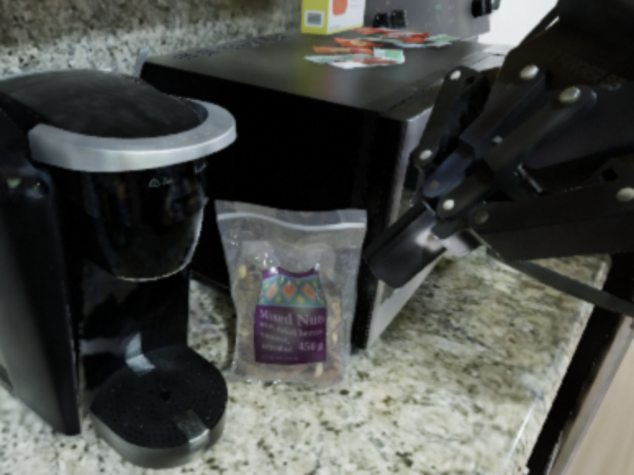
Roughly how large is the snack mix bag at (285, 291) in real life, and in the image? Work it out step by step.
True span ≈ 18.0 cm
Edge pixels: (279, 381), (291, 211)
Apparent span = √((291 - 279)² + (381 - 211)²) = 170 px
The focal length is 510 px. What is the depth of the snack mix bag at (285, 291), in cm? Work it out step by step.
Depth = focal length × true span / apparent span = 510 × 18.0 / 170 = 54.0 cm
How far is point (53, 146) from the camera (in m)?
0.328
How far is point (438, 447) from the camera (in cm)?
48.9
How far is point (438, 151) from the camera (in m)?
0.228
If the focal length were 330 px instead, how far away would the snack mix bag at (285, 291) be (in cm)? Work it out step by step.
Depth = focal length × true span / apparent span = 330 × 18.0 / 170 = 34.9 cm
